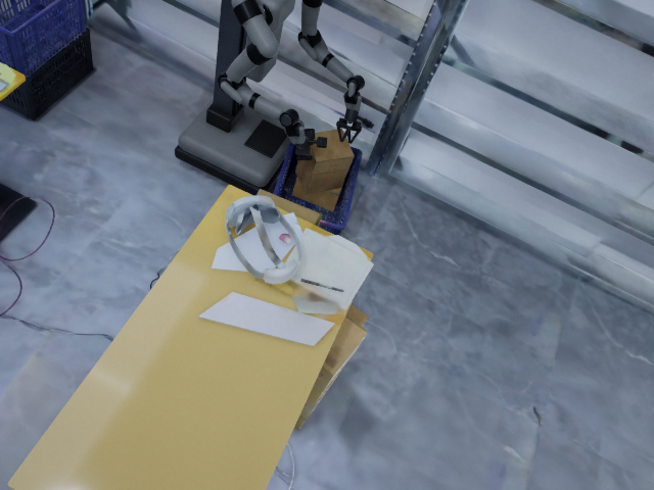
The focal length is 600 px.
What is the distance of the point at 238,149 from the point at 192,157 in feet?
0.749

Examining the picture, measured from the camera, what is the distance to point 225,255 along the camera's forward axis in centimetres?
189.6

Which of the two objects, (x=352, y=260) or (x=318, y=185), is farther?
(x=318, y=185)

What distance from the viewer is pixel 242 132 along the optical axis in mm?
2905

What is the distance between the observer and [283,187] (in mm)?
3011

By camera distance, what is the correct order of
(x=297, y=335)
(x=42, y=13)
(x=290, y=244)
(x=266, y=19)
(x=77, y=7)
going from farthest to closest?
(x=77, y=7)
(x=42, y=13)
(x=266, y=19)
(x=290, y=244)
(x=297, y=335)

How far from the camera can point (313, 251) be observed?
1975mm

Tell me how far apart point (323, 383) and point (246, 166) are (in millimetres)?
1237

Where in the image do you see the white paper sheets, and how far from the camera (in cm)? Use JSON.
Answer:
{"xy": [329, 260], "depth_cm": 197.0}

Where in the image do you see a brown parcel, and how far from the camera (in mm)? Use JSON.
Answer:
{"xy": [329, 200], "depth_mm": 2933}

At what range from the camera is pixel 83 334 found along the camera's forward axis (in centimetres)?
240.7

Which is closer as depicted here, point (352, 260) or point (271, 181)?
point (352, 260)

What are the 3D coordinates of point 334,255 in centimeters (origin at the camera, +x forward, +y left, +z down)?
(198.5, -2.5, 3.5)

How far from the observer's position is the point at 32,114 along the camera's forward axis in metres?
2.890

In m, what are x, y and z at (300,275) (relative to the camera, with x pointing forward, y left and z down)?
(1.917, 0.083, 0.096)

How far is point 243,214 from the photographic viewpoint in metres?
1.896

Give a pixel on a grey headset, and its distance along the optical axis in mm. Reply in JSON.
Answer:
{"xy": [266, 208], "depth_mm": 1929}

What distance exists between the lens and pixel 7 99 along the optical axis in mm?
2884

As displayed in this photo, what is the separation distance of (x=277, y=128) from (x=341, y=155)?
1.483 ft

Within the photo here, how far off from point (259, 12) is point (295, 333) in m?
1.200
